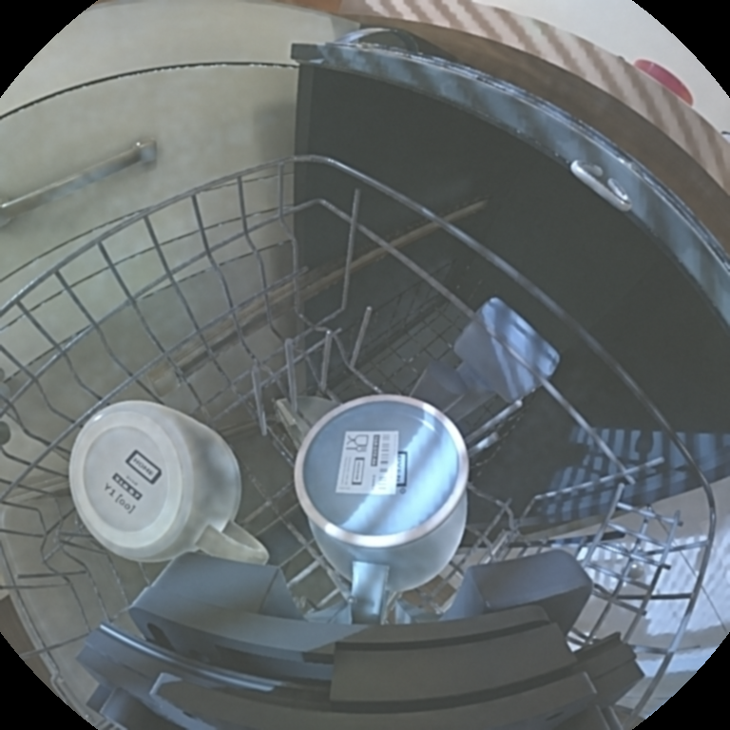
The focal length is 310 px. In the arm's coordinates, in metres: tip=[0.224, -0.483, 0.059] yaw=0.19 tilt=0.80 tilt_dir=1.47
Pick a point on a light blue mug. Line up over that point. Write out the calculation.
Light blue mug: pixel (366, 484)
Spot straight below the gripper: (338, 589)
Offset right in the picture ≈ -0.014 m, after correcting for the viewing angle (in raw pixels, the point is right of the landing spot)
Offset up in the picture ≈ 0.057 m
Picture right, in the arm's axes = (cos(yaw), sin(yaw)) = (cos(0.19), sin(0.19)) = (0.982, 0.189)
Picture up, in the arm's axes = (-sin(yaw), cos(yaw)) = (-0.189, 0.982)
Move = offset right × picture right + offset up × picture up = -0.014 × (0.982, 0.189) + 0.057 × (-0.189, 0.982) = (-0.025, 0.053) m
Target = tip + move = (0.224, -0.483) + (-0.025, 0.053) = (0.199, -0.430) m
Distance to move = √((-0.025)² + 0.053²) = 0.059 m
Lined up to begin with (within 0.02 m)? 0.059 ≥ 0.02, so no
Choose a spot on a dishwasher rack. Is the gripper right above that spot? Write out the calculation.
Dishwasher rack: pixel (487, 369)
Spot straight below the gripper: (338, 589)
Offset right in the picture ≈ 0.078 m
Offset up in the picture ≈ 0.145 m
Picture right, in the arm's axes = (cos(yaw), sin(yaw)) = (cos(0.19), sin(0.19)) = (0.982, 0.189)
Picture up, in the arm's axes = (-sin(yaw), cos(yaw)) = (-0.189, 0.982)
Move = offset right × picture right + offset up × picture up = 0.078 × (0.982, 0.189) + 0.145 × (-0.189, 0.982) = (0.049, 0.157) m
Target = tip + move = (0.224, -0.483) + (0.049, 0.157) = (0.273, -0.326) m
Distance to move = √(0.049² + 0.157²) = 0.164 m
Lined up (within 0.02 m)? 0.164 ≥ 0.02, so no
